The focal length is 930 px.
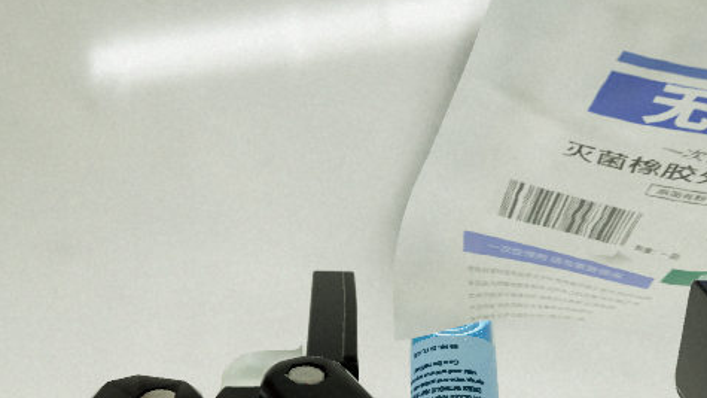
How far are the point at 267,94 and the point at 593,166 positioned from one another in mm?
85

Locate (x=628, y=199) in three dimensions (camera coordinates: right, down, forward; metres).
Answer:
(0.074, 0.000, 0.252)

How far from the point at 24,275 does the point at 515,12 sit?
0.202 meters

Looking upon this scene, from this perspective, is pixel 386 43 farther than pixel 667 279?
No

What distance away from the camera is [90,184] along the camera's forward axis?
0.271 meters

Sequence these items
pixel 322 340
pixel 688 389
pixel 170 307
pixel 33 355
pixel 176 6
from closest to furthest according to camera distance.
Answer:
pixel 322 340, pixel 688 389, pixel 176 6, pixel 170 307, pixel 33 355

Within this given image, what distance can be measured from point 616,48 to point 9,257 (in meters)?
0.208

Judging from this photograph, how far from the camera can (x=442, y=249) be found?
0.286 m

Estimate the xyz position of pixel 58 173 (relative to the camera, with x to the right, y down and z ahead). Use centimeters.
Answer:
(-8.4, -0.7, 26.7)

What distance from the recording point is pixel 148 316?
0.347m

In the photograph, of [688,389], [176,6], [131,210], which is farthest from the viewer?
[131,210]

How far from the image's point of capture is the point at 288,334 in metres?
0.358

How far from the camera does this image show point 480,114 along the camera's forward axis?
0.231 meters

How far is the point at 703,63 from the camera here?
0.666 ft

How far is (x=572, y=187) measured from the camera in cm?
25.1

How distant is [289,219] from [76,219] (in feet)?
0.217

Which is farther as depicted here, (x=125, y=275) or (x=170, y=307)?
(x=170, y=307)

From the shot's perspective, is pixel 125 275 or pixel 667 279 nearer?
pixel 667 279

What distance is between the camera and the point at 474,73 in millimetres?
218

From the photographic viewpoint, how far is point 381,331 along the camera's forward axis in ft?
1.163

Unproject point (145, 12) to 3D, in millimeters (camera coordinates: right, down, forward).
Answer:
(-47, -42, 212)

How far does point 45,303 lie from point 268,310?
0.082m

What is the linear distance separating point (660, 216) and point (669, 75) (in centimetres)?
6.1
